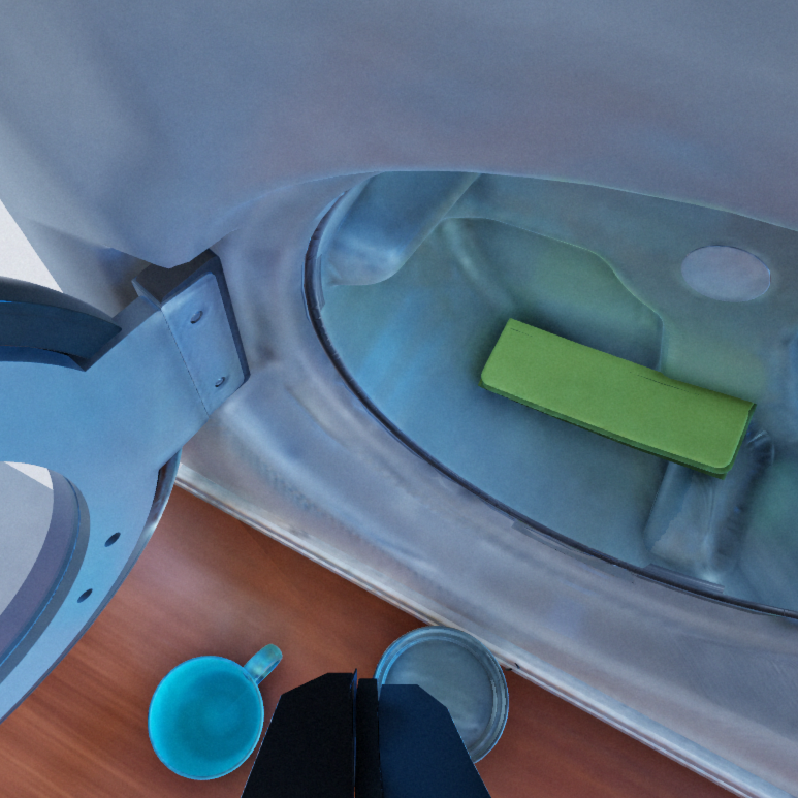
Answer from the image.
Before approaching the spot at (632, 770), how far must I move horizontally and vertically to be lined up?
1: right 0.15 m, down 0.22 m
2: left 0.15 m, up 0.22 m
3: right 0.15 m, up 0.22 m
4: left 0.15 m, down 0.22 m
1
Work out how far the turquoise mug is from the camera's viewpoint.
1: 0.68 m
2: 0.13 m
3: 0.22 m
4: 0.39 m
4
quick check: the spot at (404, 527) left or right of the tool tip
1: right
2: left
1
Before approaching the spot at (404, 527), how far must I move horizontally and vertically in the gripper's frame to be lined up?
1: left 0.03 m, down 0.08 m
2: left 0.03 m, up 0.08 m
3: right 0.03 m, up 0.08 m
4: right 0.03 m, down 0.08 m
4
